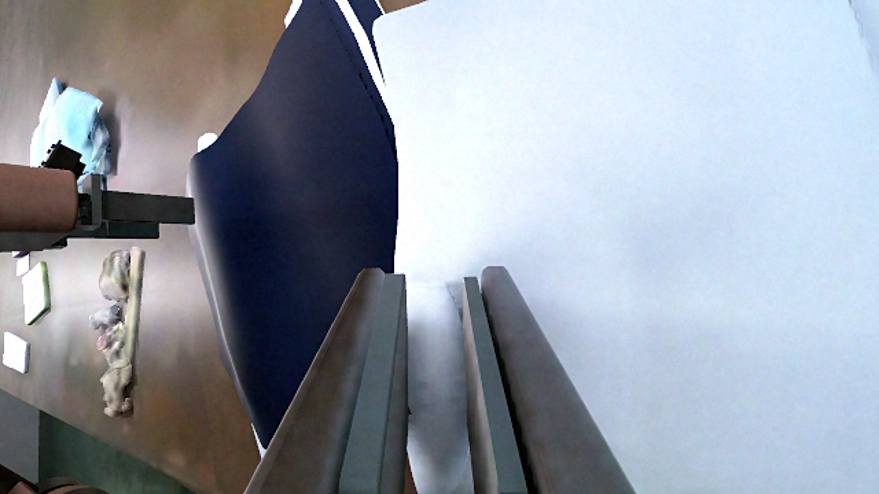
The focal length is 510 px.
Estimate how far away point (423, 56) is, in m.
0.105
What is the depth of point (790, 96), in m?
0.116
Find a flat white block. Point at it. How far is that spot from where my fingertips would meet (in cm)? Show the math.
Where the fingertips would meet: pixel (434, 334), depth ≈ 8.1 cm
Flat white block: pixel (18, 360), depth ≈ 145.5 cm
Forward = object depth − fingertip depth = 145.5 − 8.1 = 137.4 cm
Right of the fingertips ≈ -119.0 cm
Down from the fingertips ≈ 30.7 cm
Total distance = √(forward² + right² + down²) = √(137.4² + (-119.0)² + 30.7²) = 184.3 cm
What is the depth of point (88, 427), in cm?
99.9
